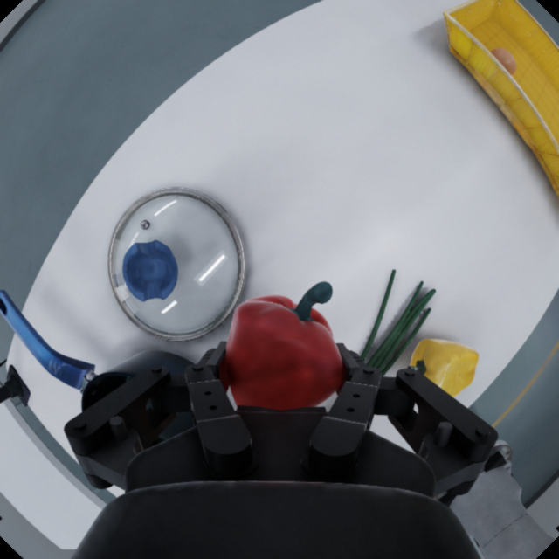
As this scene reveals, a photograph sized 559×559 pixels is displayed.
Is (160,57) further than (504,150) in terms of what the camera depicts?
Yes

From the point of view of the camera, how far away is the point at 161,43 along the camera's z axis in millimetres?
895

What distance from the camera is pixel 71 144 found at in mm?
970

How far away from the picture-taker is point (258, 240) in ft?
0.89

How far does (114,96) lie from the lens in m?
0.94

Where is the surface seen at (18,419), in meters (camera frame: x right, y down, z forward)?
(-0.638, 0.343, 0.340)

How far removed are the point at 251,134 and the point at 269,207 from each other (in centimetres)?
8.8

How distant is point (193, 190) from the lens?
256 millimetres

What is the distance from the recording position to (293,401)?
12.2 cm

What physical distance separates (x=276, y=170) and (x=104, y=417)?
26.0cm

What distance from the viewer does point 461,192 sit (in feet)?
0.84

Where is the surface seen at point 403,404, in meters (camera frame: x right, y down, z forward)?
(0.054, 0.055, 0.097)

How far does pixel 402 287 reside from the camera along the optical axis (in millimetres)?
272

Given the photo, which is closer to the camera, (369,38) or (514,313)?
(369,38)

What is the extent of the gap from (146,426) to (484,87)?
0.52 metres

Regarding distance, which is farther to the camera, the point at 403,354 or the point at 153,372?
the point at 403,354

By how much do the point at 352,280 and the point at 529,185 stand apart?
0.34m
